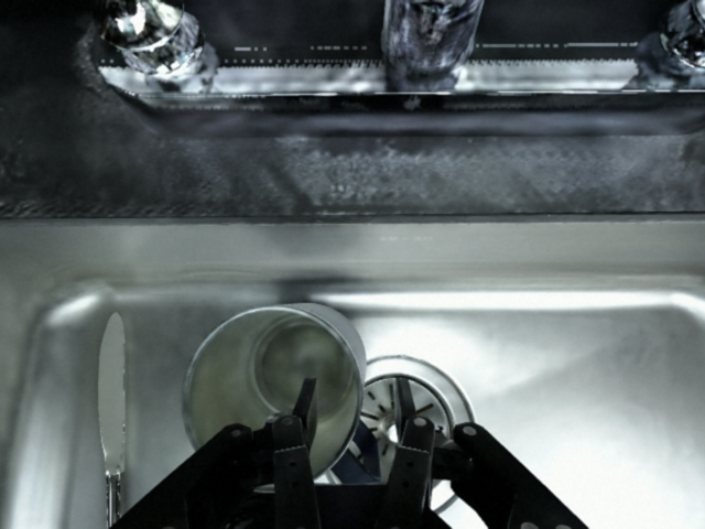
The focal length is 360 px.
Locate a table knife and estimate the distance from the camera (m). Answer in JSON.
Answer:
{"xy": [116, 390], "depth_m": 0.280}

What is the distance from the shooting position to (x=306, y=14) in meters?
0.137

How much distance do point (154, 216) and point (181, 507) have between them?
0.347 ft

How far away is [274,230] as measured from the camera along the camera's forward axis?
0.592 feet

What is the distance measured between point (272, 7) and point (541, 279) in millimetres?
239

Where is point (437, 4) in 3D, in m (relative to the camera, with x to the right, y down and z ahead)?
(0.024, -0.073, 0.101)

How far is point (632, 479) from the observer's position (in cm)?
24.6

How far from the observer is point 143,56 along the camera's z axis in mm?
130

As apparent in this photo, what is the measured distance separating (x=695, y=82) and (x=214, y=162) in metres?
0.182

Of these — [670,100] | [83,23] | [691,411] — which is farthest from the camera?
[691,411]

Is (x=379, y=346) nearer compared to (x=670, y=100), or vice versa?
(x=670, y=100)

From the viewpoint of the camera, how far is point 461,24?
0.109 meters

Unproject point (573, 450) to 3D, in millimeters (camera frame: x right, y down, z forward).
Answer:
(161, 135, 253)

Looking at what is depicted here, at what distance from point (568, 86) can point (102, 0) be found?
157 millimetres

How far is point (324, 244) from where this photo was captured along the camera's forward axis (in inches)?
8.06

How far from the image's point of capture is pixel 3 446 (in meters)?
0.259

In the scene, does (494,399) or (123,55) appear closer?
(123,55)

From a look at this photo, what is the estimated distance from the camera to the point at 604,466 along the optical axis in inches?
9.83
